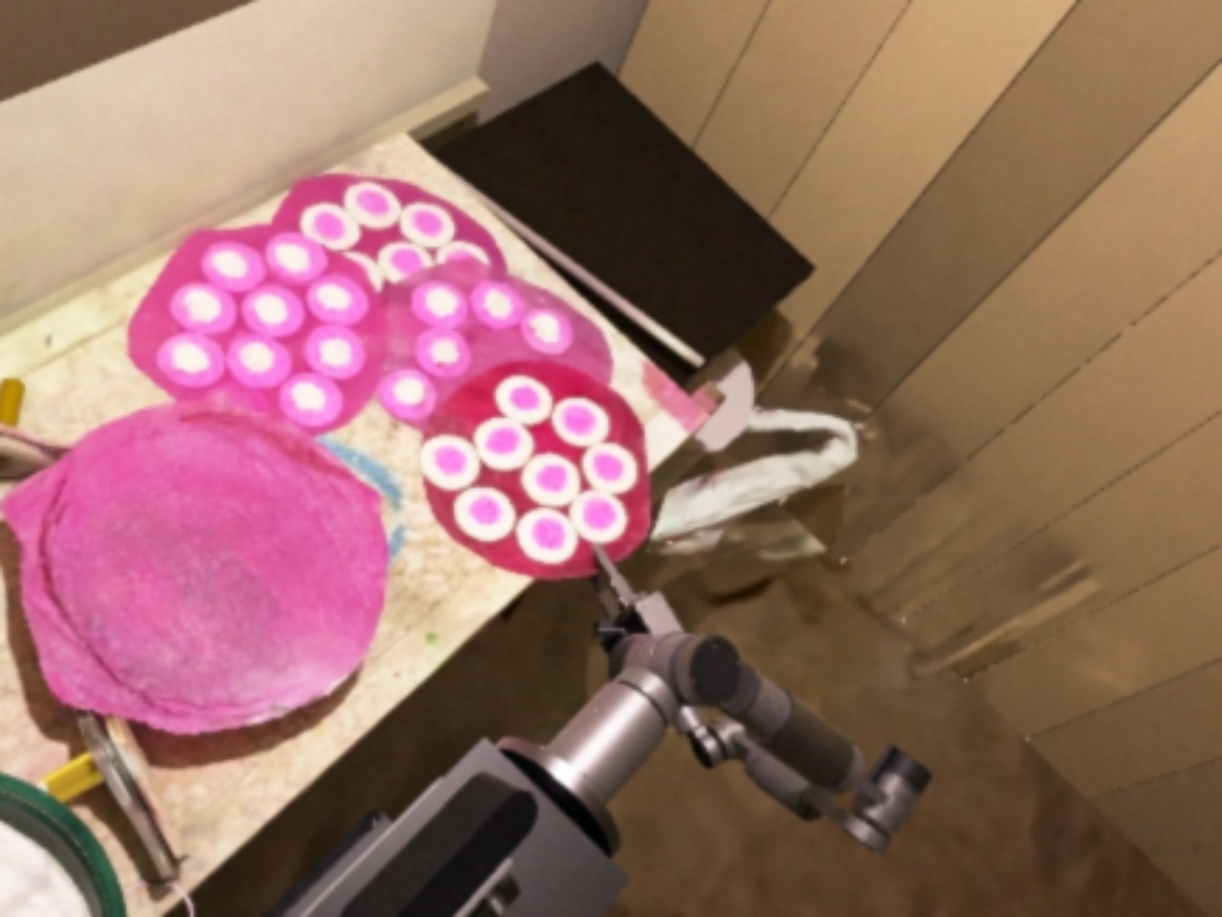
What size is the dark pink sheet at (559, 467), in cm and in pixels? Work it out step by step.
Actual size ≈ 33.7 cm
Opposite edges: (423, 479), (647, 460)
Size in the image = sqrt((647 - 423)^2 + (479 - 460)^2) = 225 px
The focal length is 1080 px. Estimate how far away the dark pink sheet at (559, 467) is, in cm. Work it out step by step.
Distance = focal length * actual size / size in the image = 1080 * 33.7 / 225 = 161.8 cm
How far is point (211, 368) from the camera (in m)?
1.43
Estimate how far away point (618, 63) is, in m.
2.25
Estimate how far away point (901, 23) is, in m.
1.80
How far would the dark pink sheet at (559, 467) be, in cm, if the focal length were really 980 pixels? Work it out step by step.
Distance = focal length * actual size / size in the image = 980 * 33.7 / 225 = 146.8 cm
